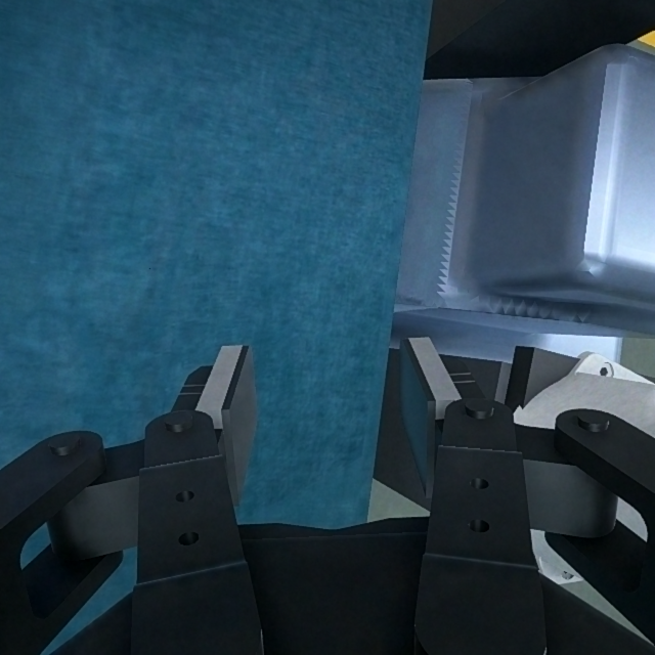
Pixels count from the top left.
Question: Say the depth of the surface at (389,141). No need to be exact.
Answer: It's 47cm away.

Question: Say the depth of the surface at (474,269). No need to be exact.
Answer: It's 64cm away.

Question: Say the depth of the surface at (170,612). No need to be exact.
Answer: It's 6cm away.

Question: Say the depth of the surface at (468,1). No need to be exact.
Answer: It's 71cm away.

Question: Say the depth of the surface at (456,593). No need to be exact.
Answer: It's 6cm away.

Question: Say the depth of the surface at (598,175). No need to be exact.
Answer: It's 51cm away.

